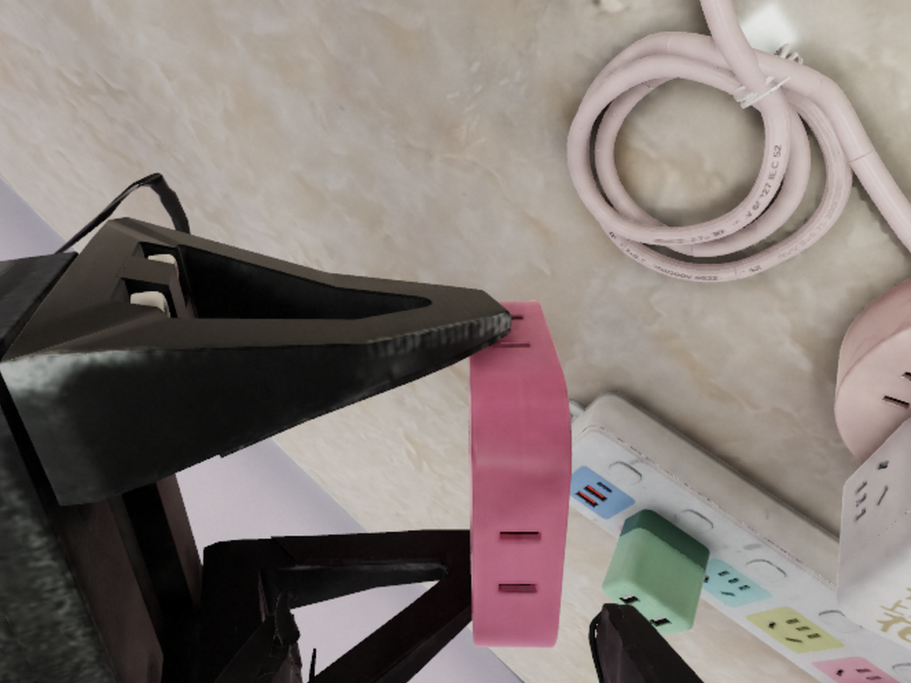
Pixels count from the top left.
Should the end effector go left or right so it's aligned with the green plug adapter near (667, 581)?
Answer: right
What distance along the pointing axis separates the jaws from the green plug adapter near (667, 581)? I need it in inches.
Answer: 5.7 inches
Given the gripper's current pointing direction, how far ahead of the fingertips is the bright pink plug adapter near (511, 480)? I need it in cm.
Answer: 1.2 centimeters
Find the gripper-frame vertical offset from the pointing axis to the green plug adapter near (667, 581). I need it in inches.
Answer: 5.8 inches down
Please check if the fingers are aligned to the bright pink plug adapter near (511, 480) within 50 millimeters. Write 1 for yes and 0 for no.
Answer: 1
